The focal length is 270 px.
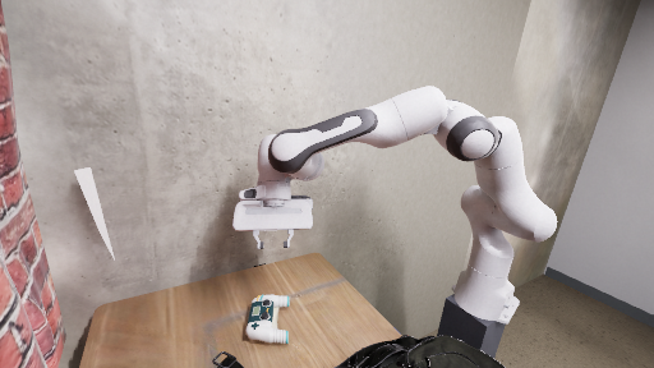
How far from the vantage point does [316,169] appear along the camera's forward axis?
0.686 m

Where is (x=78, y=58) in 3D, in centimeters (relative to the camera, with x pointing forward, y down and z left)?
(63.2, -29.1, 57.4)

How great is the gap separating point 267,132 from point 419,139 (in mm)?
728

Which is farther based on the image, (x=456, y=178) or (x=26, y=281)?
(x=456, y=178)

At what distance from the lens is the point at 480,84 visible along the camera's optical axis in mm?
1378

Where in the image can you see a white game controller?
(257, 317)

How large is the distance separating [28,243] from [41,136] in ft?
0.809

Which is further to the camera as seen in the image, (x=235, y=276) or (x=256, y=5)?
(x=235, y=276)

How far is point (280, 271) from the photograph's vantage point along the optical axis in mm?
998

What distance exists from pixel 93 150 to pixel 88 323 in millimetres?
520

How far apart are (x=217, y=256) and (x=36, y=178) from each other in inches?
19.84

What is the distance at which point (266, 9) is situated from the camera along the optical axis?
797 millimetres

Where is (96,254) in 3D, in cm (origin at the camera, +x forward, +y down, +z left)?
(76.3, 19.8, 64.3)

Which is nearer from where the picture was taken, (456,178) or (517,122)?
(456,178)

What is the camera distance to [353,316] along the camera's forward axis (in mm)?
815

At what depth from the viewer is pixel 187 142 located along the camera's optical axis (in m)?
0.794

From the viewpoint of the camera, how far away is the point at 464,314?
876mm

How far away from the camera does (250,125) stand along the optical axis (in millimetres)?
871
